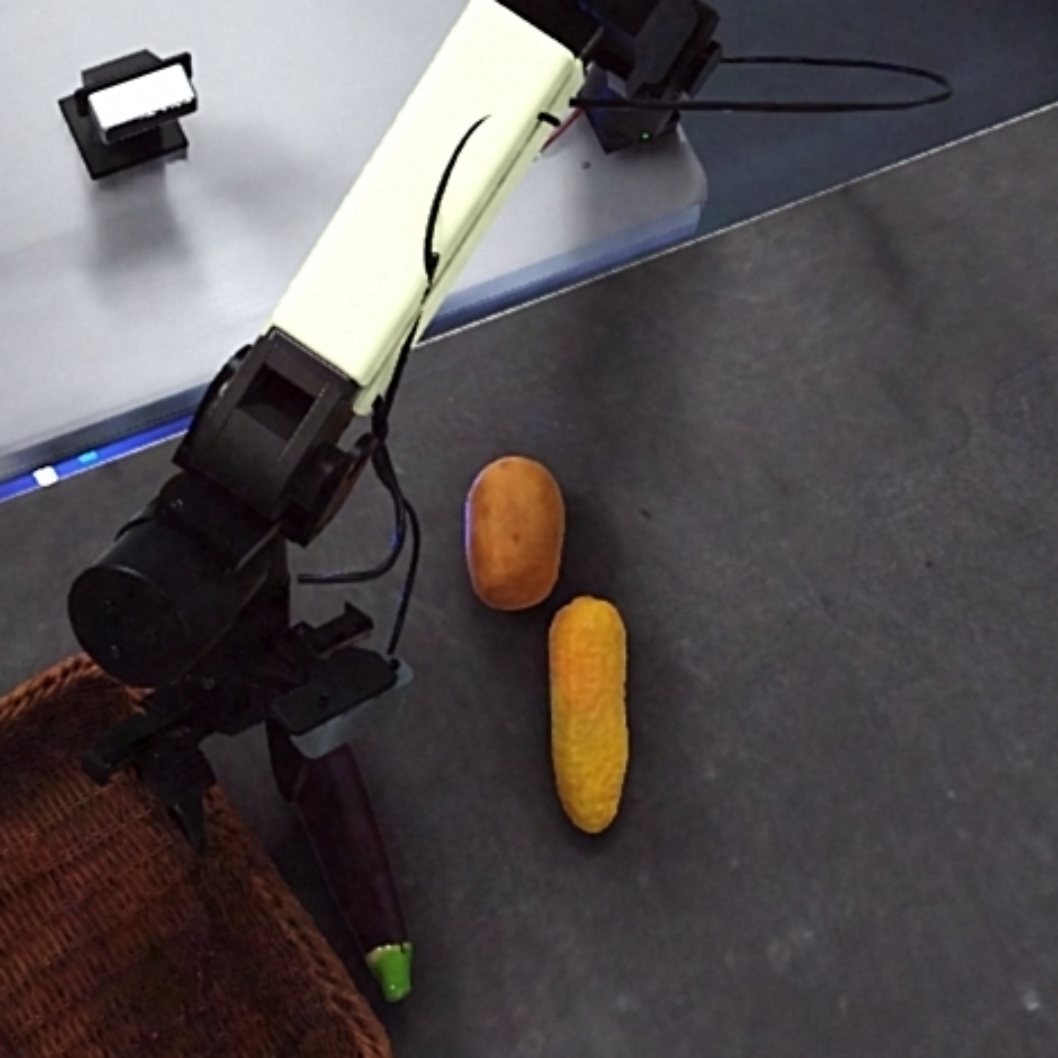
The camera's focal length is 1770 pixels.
Operator: The brown potato vegetable at (x=509, y=577) — real length? Measure in cm.
Robot: 9.0
Operator: Compared to 4 cm, is the brown potato vegetable at (x=509, y=577) wider?
Robot: Yes
Operator: Can you measure the yellow vegetable at (x=590, y=707) to the brown potato vegetable at (x=509, y=577)? Measure in cm.
Robot: 8.7
